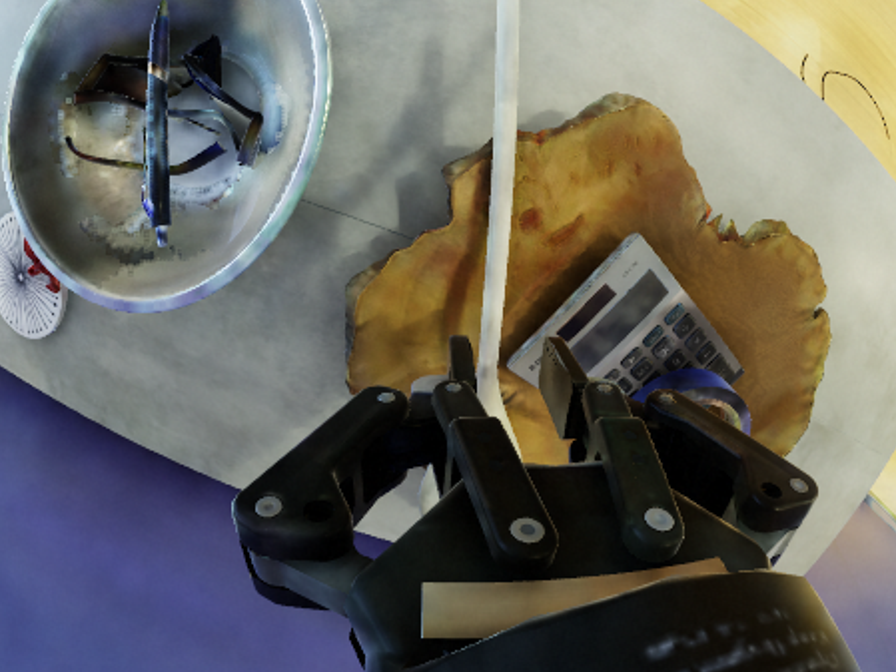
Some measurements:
1. I want to know the distance between the gripper fingertips and the wooden spoon at pixel (507, 20).
roughly 0.141 m
2. In 3D, how far are the fingertips from the pen at pixel (158, 106)?
roughly 0.204 m
3. From the end effector's own viewpoint, up or down to point at pixel (715, 379)?
down
4. Pixel (715, 379) on the left side of the tool? Write 1 for yes and 0 for no.
0
5. which direction should the robot hand go, and how much, to face pixel (857, 234) straight on
right by 0.316 m, up by 0.058 m
6. How far must you still advance to be level with pixel (715, 379)?
roughly 0.053 m
